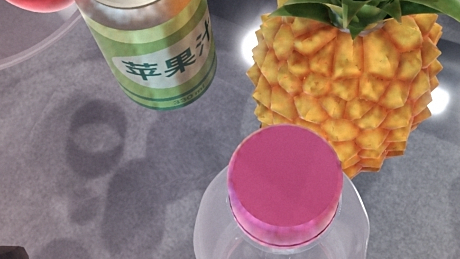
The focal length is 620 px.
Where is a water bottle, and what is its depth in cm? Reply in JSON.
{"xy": [312, 238], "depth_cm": 16.9}
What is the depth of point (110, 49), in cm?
33.1
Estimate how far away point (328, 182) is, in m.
0.158
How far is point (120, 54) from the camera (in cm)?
33.0
